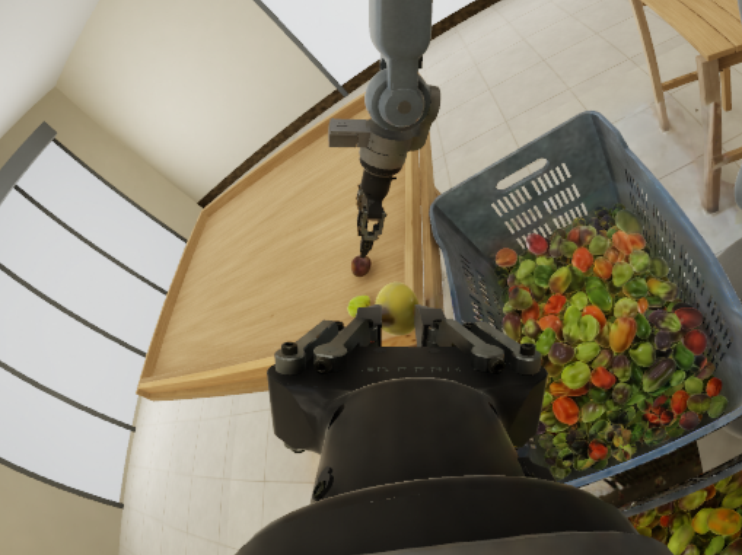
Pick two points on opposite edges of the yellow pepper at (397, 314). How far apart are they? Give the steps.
Real size ≈ 3.1 cm
Edges: (397, 282), (397, 334)
Size in the image = 334 - 282 = 52 px
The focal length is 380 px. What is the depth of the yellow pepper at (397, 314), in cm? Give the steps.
Depth = focal length · real size / size in the image = 380 · 3.1 / 52 = 22.7 cm
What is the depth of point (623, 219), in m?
0.691
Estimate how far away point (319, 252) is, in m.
0.913
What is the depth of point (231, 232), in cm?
137.2
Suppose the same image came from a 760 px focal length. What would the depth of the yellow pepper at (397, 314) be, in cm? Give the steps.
Depth = focal length · real size / size in the image = 760 · 3.1 / 52 = 45.3 cm
